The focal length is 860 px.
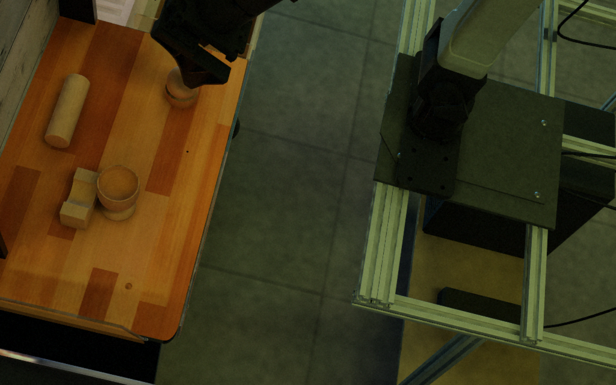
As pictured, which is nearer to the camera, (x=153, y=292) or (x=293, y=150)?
(x=153, y=292)

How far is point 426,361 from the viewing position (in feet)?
3.762

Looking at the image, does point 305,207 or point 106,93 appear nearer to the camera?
point 106,93

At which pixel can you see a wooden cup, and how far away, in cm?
(116, 206), 95.1 cm

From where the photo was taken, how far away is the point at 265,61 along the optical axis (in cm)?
179.9

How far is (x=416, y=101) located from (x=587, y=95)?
103.8 centimetres

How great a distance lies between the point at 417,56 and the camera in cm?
109.1

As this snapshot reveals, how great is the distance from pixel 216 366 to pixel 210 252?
8.36 inches

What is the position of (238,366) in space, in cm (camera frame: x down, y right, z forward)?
(30.2, -12.1, 149.7)

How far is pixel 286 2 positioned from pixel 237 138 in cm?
36.7

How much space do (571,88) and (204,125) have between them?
1134mm

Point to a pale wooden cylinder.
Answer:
[78,93]

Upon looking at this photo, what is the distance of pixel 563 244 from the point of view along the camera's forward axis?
1745 mm

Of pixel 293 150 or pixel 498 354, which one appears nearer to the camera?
pixel 498 354

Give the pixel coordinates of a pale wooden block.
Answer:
(82, 190)

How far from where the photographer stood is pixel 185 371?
4.838 ft

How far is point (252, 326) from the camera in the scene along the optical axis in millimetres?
1535

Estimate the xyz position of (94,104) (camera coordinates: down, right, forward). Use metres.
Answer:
(-0.107, -0.261, 1.056)

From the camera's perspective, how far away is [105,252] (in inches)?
38.34

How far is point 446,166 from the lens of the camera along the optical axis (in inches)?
40.36
